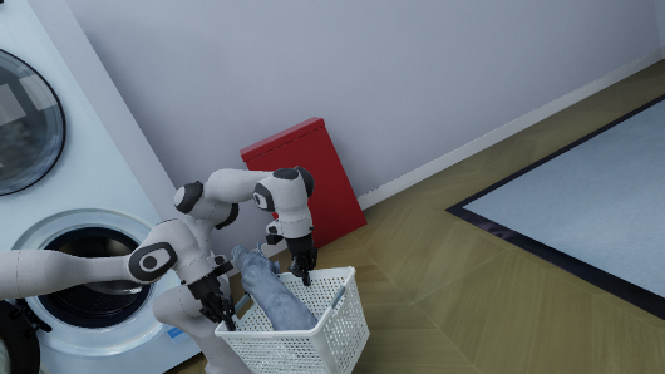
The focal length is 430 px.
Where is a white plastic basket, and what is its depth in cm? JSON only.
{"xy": [318, 335], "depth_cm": 100.3}
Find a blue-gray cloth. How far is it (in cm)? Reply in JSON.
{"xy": [266, 290], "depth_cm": 117.2}
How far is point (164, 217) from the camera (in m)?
1.598
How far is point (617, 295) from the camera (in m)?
1.152
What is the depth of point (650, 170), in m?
1.666
